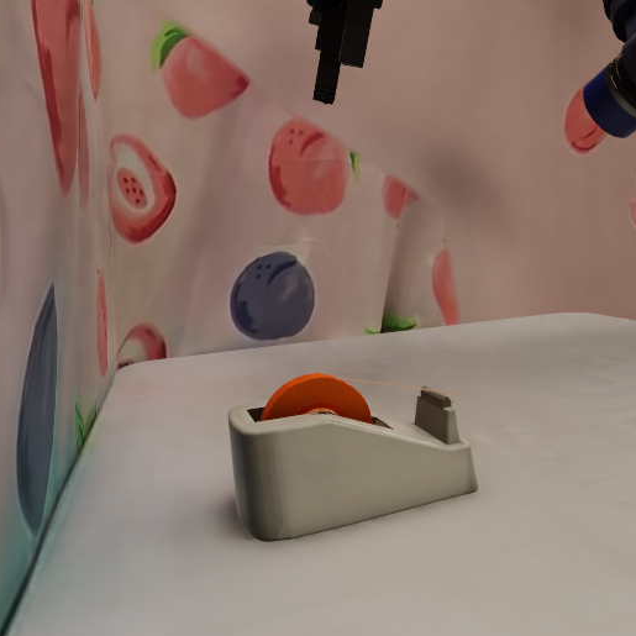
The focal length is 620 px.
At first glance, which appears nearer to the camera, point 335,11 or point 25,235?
point 25,235

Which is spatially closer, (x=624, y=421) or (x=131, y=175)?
(x=624, y=421)

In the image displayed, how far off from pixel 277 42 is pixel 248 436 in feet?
1.941

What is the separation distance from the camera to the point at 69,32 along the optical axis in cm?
31.1

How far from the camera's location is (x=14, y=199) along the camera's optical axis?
22.8 cm

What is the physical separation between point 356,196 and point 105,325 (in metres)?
0.352

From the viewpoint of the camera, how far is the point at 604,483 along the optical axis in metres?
0.304

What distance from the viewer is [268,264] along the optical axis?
30.25 inches

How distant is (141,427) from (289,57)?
0.484 m

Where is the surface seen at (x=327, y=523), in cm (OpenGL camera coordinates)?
(0.4, -9.3, -27.9)

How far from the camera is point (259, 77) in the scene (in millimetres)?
734

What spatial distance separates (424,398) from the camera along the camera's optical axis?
331 mm

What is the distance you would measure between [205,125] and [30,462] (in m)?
0.528

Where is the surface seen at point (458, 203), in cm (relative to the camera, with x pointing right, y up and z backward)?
(19.0, 15.4, -84.0)

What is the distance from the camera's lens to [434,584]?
230 millimetres

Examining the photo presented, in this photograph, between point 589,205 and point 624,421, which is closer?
point 624,421

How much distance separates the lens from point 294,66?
746 millimetres

